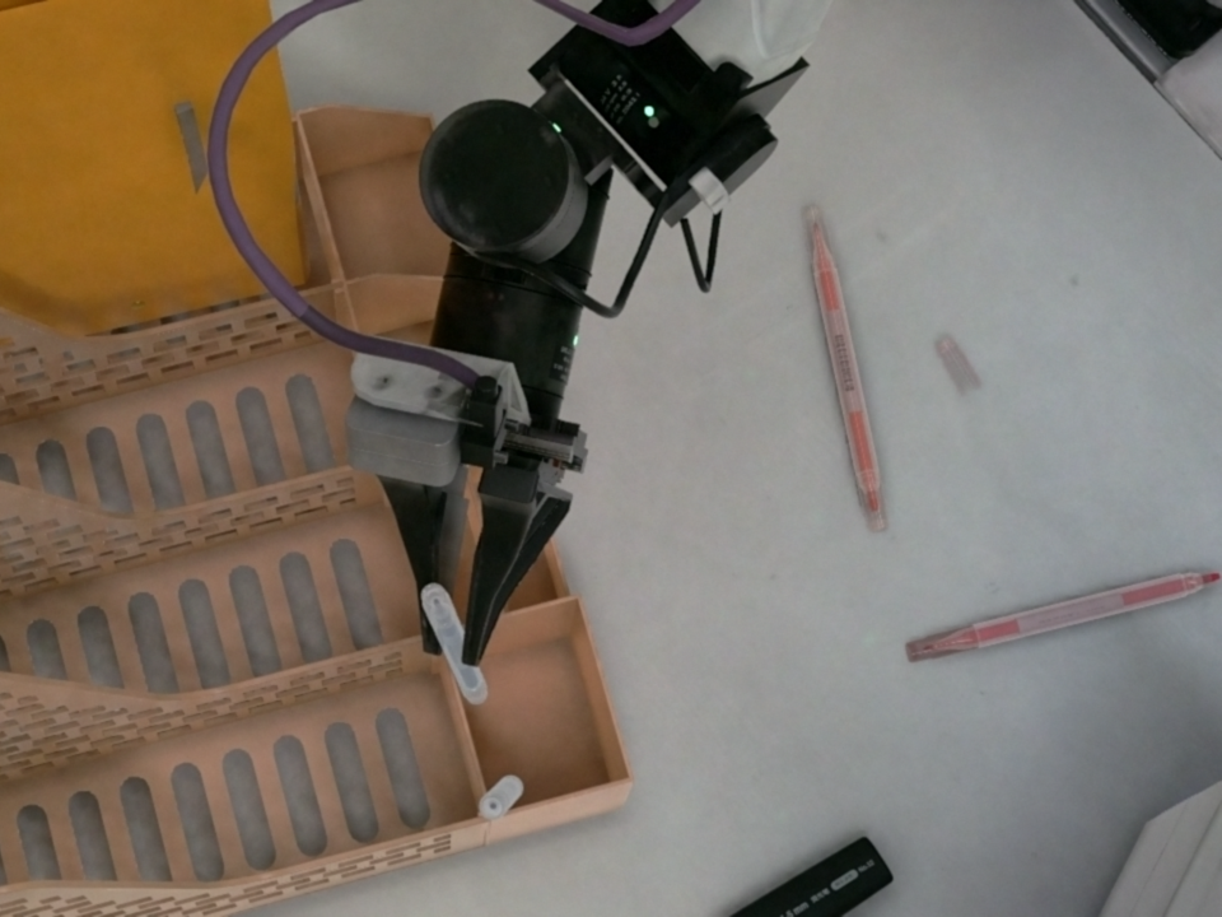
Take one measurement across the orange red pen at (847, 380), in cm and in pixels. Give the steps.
Actual size ~ 9.7 cm
Opposite edges: (824, 268), (867, 471)
Size in the image = sqrt((867 - 824)**2 + (471 - 268)**2) = 208 px
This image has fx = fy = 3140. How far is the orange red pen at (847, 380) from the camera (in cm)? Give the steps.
Depth = focal length * actual size / size in the image = 3140 * 9.7 / 208 = 146.4 cm
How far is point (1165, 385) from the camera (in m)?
1.445
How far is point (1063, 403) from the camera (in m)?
1.444
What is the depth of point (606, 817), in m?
1.402
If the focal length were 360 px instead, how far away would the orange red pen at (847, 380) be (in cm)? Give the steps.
Depth = focal length * actual size / size in the image = 360 * 9.7 / 208 = 16.8 cm
